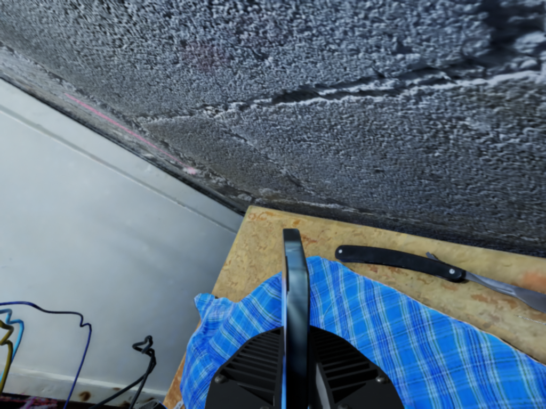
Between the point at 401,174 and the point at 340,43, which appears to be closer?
the point at 340,43

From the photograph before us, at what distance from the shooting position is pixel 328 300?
430mm

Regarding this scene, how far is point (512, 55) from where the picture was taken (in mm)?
150

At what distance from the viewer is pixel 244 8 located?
0.185 meters

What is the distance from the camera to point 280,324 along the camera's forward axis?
0.420 metres

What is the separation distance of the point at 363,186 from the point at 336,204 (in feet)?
0.351

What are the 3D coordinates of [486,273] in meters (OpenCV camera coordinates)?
(0.183, 0.059, 0.336)

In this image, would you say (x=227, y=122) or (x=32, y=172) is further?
(x=32, y=172)

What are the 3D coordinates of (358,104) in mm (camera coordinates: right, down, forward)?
(49, -58, 226)

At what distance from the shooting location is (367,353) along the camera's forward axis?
0.367m

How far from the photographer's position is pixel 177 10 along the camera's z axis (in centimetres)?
20.8

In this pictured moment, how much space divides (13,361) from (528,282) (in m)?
0.677

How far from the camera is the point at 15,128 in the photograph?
55.9cm

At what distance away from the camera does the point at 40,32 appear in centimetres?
31.4

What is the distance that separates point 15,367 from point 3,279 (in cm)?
13.8

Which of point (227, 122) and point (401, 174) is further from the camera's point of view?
point (227, 122)

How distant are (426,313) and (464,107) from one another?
214 mm

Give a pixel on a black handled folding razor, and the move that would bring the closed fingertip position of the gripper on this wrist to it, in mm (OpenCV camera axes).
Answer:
[409,263], offset (122, -9, 203)
